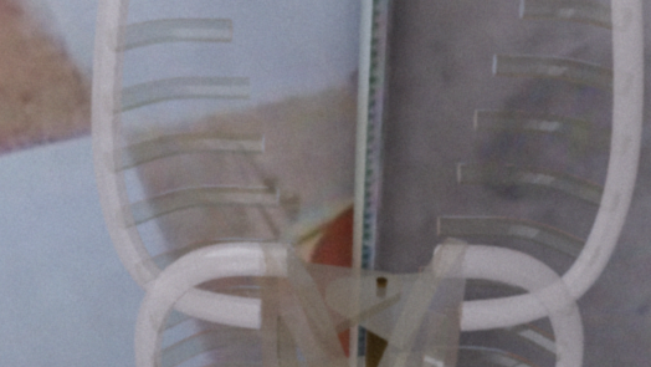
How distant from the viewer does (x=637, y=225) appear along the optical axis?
0.14 metres

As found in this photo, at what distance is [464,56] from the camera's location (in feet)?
0.40

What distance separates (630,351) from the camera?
158 mm

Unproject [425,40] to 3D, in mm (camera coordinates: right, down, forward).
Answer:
(17, -24, 120)

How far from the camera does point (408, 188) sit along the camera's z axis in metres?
0.13

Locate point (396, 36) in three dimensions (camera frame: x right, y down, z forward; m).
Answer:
(0.012, -0.024, 0.120)

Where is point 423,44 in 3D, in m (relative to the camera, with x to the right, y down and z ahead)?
(0.016, -0.023, 0.120)

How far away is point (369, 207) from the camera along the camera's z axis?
10.6 cm

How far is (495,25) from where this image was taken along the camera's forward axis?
0.392 ft

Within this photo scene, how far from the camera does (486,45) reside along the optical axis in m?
0.12

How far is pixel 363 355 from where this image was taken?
0.395 feet

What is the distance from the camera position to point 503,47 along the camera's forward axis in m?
0.12
